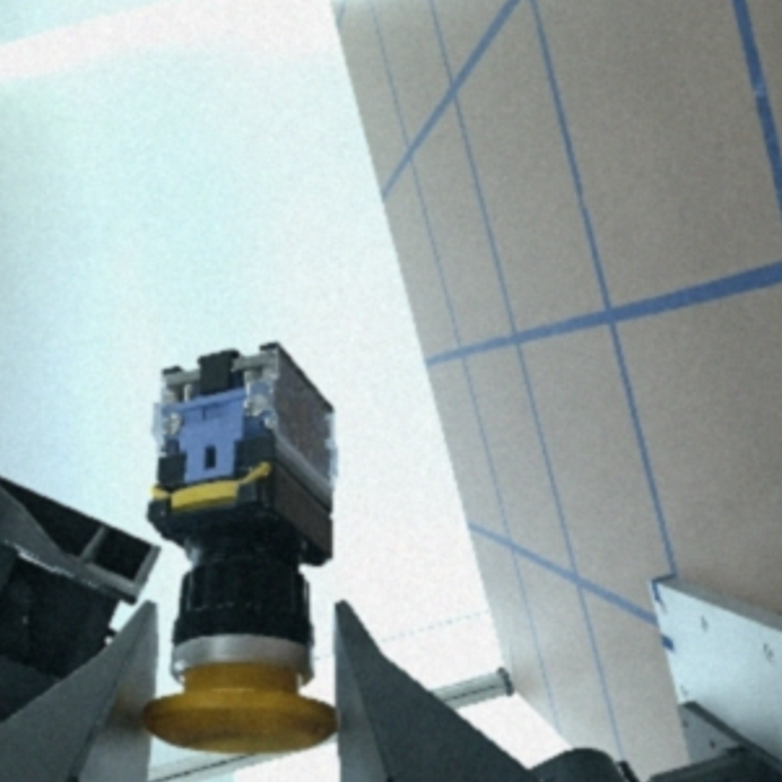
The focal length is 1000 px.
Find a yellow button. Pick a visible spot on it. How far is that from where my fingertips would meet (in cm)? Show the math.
Where the fingertips would meet: pixel (251, 627), depth ≈ 21.2 cm
Yellow button: pixel (261, 427), depth ≈ 20.3 cm
Forward = object depth - fingertip depth = 20.3 - 21.2 = -0.9 cm
Right of the fingertips ≈ 0.2 cm
Down from the fingertips ≈ -4.2 cm
Distance = sqrt(forward^2 + right^2 + down^2) = sqrt((-0.9)^2 + 0.2^2 + (-4.2)^2) = 4.3 cm
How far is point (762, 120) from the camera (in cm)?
46.4
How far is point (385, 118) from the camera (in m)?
1.24
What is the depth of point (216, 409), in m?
0.21
